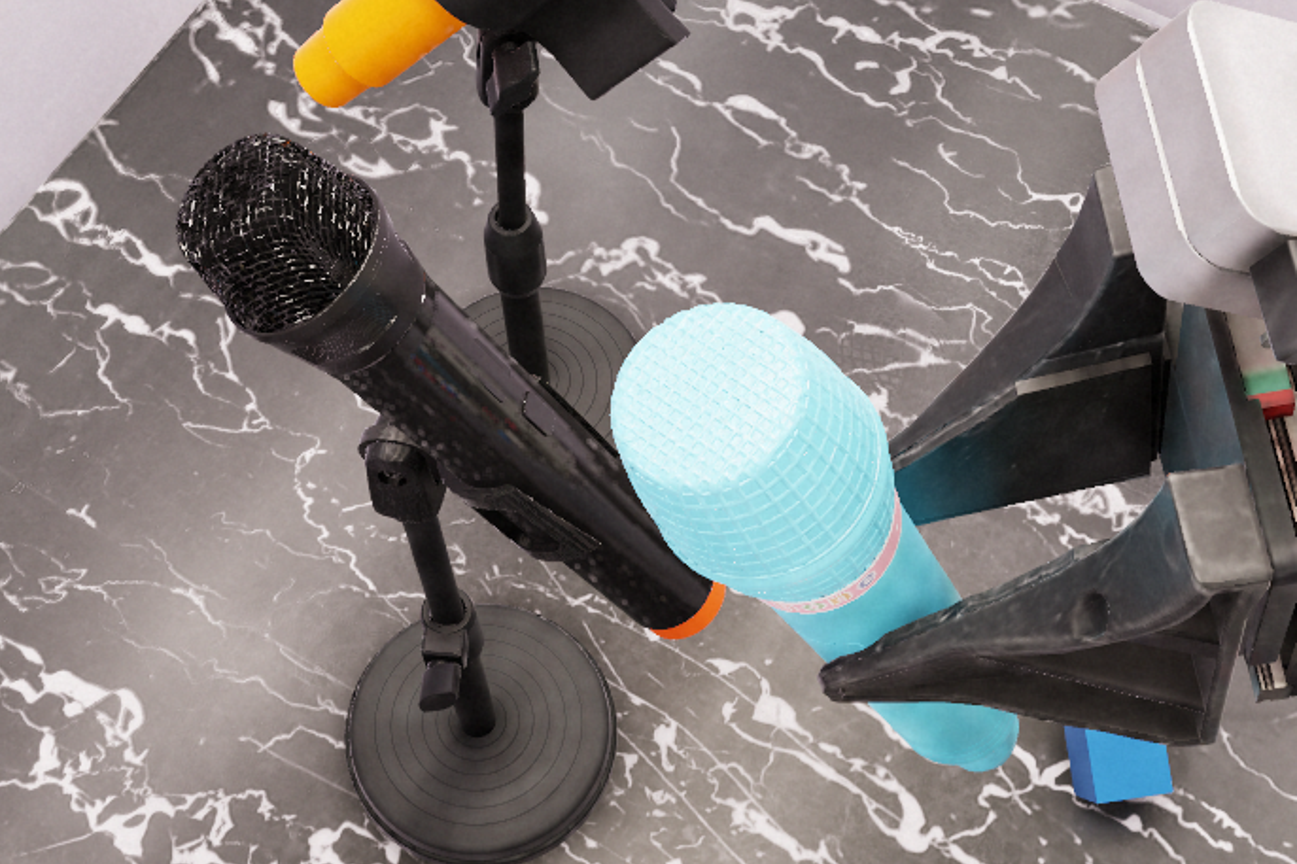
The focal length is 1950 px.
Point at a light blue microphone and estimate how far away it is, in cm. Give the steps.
Pixel: (783, 513)
Opposite edges: (663, 535), (882, 425)
Size in the image = sqrt((882 - 663)**2 + (535 - 425)**2) = 245 px
Actual size ~ 4.5 cm
Depth = focal length * actual size / size in the image = 1950 * 4.5 / 245 = 35.8 cm
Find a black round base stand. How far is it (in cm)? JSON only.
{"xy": [634, 27], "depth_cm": 65.0}
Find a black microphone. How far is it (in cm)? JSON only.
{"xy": [343, 263], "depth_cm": 48.3}
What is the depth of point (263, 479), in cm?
90.1
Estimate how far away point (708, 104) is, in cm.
99.0
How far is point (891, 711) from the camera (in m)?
0.45
